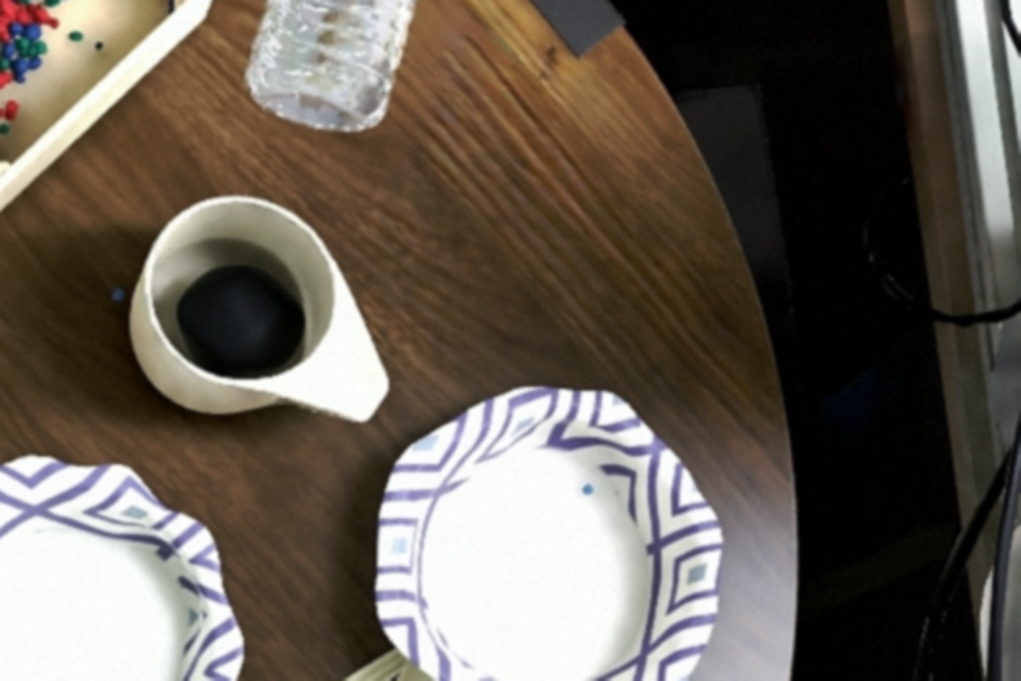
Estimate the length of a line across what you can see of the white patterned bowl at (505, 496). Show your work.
Physical span ≈ 14.9 cm
Opposite edges: (377, 533), (721, 533)
Span in pixels = 721 - 377 = 344 px
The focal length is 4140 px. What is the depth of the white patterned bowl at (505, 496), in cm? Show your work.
Depth = focal length · physical span / span in pixels = 4140 · 14.9 / 344 = 179.3 cm
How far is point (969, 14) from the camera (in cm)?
207.0
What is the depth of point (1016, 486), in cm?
131.3
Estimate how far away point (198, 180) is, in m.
1.788
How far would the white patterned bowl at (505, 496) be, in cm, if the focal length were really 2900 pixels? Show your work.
Depth = focal length · physical span / span in pixels = 2900 · 14.9 / 344 = 125.6 cm
